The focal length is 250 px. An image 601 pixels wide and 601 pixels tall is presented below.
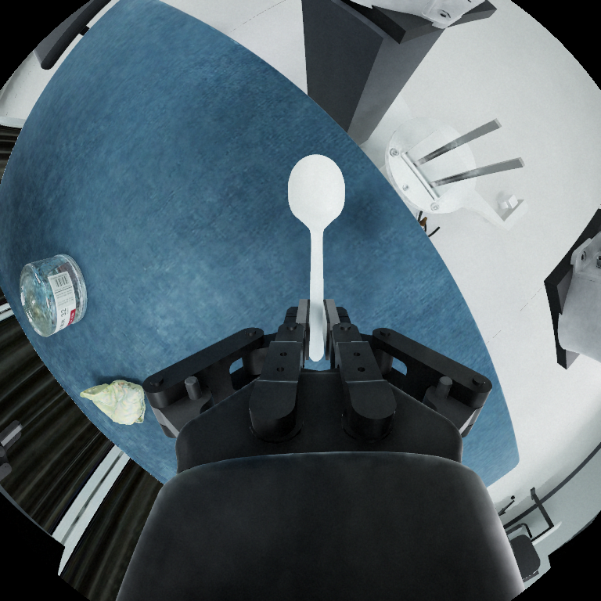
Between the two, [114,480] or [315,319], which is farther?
[114,480]

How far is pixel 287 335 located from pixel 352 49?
36.1 cm

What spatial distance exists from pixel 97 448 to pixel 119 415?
0.988ft

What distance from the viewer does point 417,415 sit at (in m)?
0.06

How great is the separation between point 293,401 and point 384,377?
6.4cm

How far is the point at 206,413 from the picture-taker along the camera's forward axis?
67 millimetres

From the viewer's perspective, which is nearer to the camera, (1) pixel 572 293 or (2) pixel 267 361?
(2) pixel 267 361

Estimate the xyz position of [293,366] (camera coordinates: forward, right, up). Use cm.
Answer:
(8.0, -0.2, -2.1)

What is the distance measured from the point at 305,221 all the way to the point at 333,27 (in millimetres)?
305

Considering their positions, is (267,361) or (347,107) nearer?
(267,361)

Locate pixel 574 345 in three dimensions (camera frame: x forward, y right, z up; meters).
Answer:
(0.192, 0.369, -0.061)

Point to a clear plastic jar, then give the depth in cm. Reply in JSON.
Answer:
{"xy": [53, 276], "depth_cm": 19.6}

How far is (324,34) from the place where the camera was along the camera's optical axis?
209 millimetres

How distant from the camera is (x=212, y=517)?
0.068 ft

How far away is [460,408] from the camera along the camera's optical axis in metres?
0.07

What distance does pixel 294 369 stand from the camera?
0.257 ft

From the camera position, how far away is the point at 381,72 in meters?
0.24

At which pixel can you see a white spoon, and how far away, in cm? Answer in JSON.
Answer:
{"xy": [308, 181], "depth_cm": 14.3}

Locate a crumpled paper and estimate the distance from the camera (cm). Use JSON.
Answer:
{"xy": [131, 402], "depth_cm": 26.4}

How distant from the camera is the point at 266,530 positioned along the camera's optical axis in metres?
0.02
